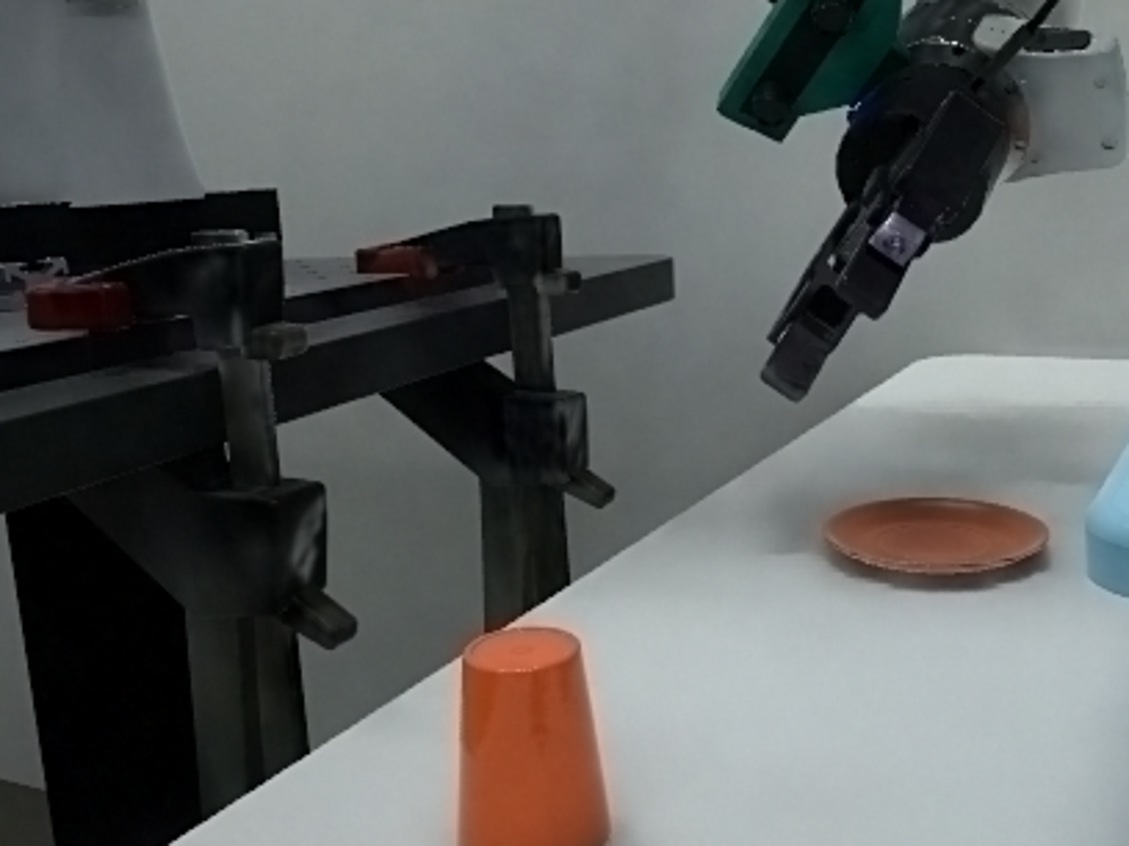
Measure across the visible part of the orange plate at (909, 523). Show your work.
Real span ≈ 9.7 cm
Edges: (822, 534), (1048, 534)
Span in the image = 1048 − 822 = 226 px
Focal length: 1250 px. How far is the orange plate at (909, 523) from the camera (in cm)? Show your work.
Depth = focal length × real span ÷ span in the image = 1250 × 9.7 ÷ 226 = 53.7 cm
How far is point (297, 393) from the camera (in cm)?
45.0
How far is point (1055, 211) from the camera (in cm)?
100.3
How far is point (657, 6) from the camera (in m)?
1.10
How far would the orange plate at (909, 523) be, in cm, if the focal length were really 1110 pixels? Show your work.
Depth = focal length × real span ÷ span in the image = 1110 × 9.7 ÷ 226 = 47.6 cm
